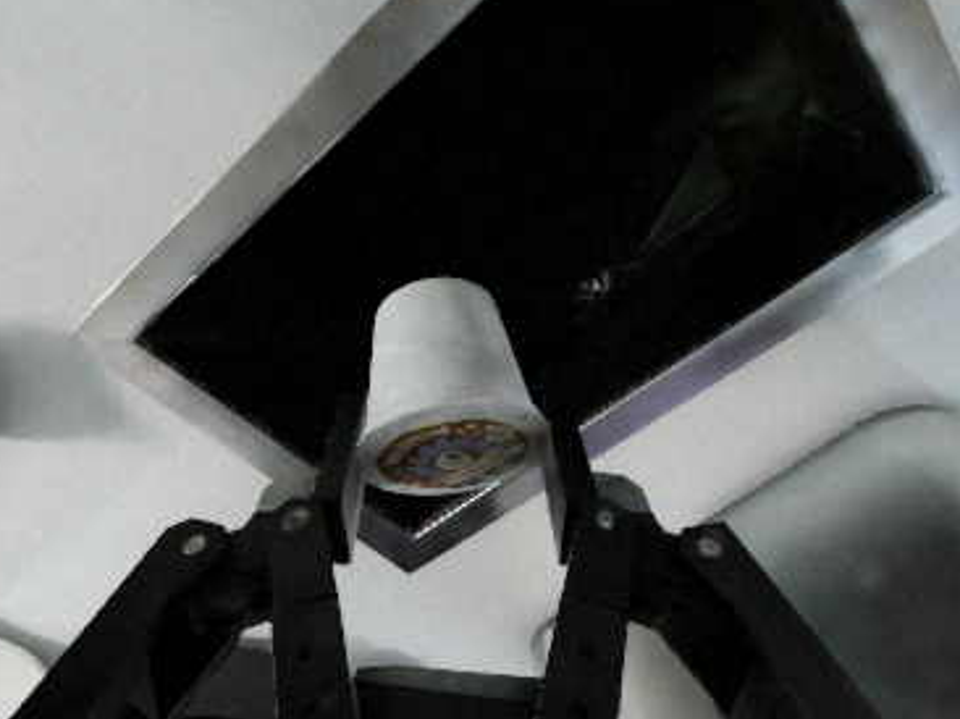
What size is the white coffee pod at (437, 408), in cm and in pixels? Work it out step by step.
Real span: about 5.9 cm
Edges: (388, 296), (474, 490)
Span in the image = sqrt((474 - 388)^2 + (490 - 296)^2) = 212 px
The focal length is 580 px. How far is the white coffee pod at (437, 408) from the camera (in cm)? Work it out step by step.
Distance from the camera = focal length * real span / span in the image = 580 * 5.9 / 212 = 16.1 cm
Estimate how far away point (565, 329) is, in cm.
35.0
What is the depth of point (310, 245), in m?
0.530
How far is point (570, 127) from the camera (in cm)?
48.8
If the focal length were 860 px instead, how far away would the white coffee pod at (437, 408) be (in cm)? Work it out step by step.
Distance from the camera = focal length * real span / span in the image = 860 * 5.9 / 212 = 23.9 cm
